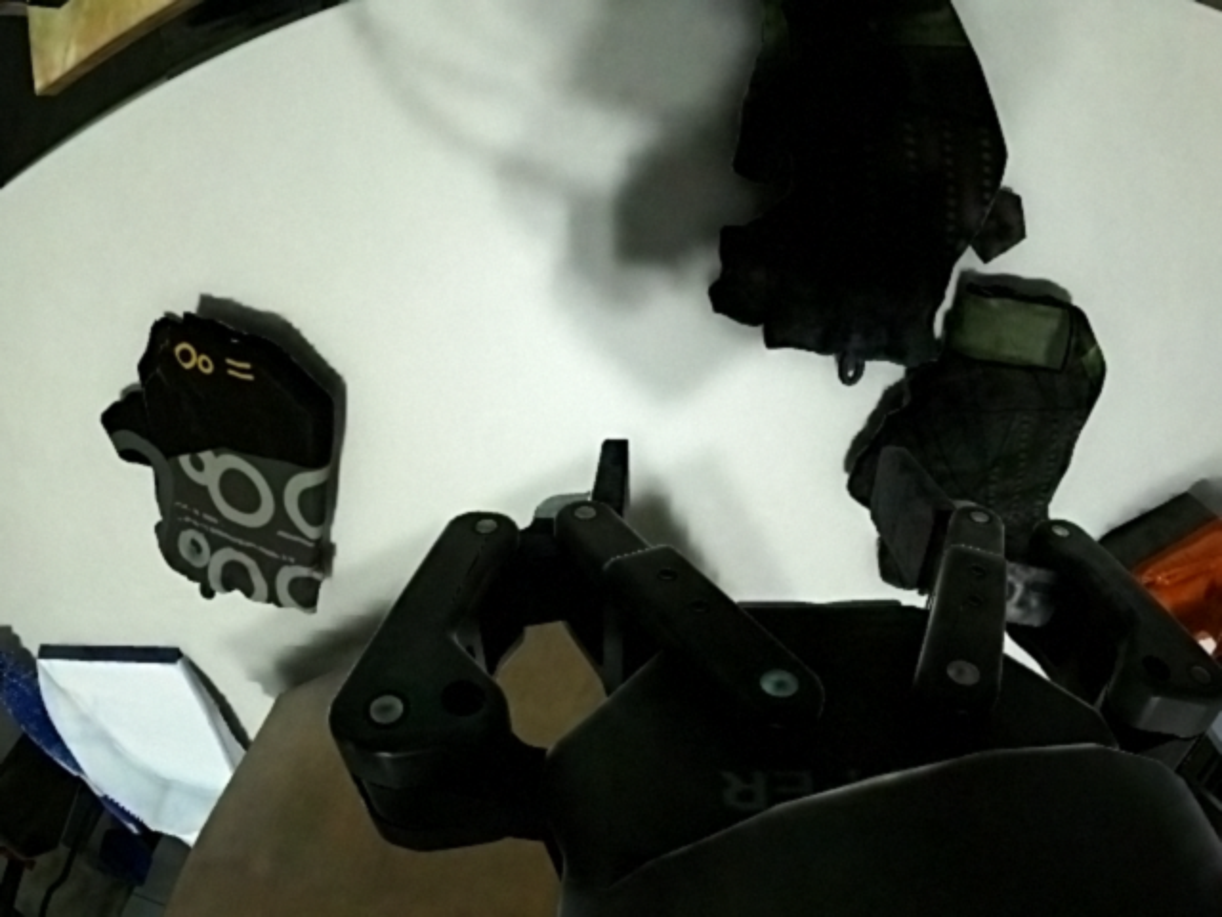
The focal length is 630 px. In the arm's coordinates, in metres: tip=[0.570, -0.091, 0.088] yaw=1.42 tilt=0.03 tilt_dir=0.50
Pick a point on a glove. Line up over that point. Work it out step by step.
Glove: pixel (205, 404)
Where the gripper would land: (710, 350)
Offset right in the picture ≈ -0.238 m
Offset up in the picture ≈ -0.013 m
Picture right, in the arm's axes = (cos(yaw), sin(yaw)) = (cos(1.42), sin(1.42)) = (0.150, 0.989)
Picture up, in the arm's axes = (-sin(yaw), cos(yaw)) = (-0.989, 0.150)
Move = offset right × picture right + offset up × picture up = -0.238 × (0.150, 0.989) + (-0.013) × (-0.989, 0.150) = (-0.023, -0.237) m
Goal = tip + move = (0.570, -0.091) + (-0.023, -0.237) = (0.547, -0.328) m
Length of the move = √((-0.023)² + (-0.237)²) = 0.238 m
Already lined up (within 0.02 m)? 0.238 ≥ 0.02, so no
